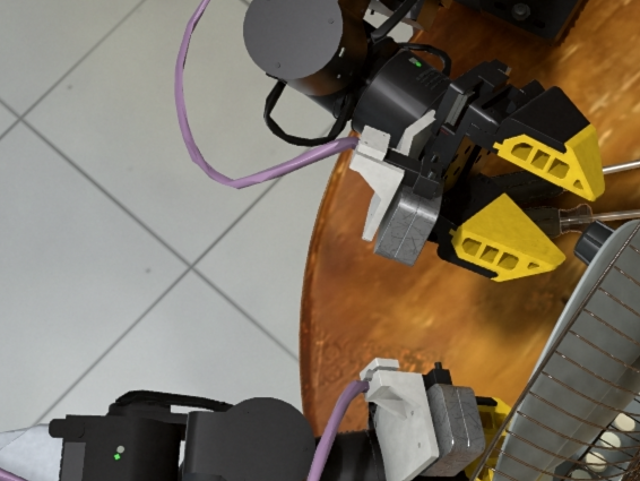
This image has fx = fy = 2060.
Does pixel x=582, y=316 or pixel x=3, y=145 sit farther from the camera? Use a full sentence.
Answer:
Looking at pixel x=582, y=316 and pixel x=3, y=145, the one further back is pixel x=3, y=145.
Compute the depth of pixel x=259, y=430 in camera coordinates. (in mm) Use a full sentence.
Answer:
As far as I can tell, pixel x=259, y=430 is 1130 mm from the camera.
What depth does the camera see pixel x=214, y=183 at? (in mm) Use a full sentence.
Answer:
Measured from the camera, pixel x=214, y=183 is 2456 mm away.
